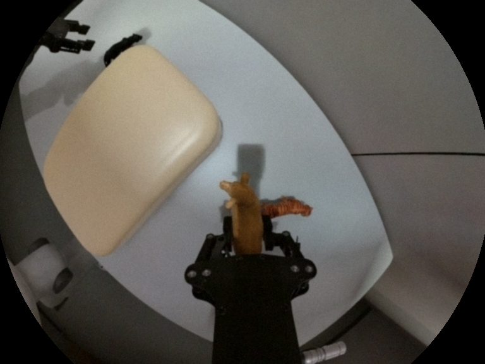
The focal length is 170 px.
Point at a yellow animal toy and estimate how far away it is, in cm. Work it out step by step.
Location: (244, 236)
Endpoints: (232, 217), (260, 210)
Size in pixels = sqrt((260 - 232)^2 + (217 - 210)^2) = 29 px
Actual size ≈ 2.6 cm
Depth = focal length * actual size / size in pixels = 170 * 2.6 / 29 = 15.2 cm
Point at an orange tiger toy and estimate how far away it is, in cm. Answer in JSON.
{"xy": [290, 206], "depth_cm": 26.4}
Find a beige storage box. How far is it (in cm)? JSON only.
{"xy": [110, 196], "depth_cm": 19.2}
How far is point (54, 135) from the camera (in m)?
0.222
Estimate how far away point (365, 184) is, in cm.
34.3
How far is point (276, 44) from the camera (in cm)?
26.0
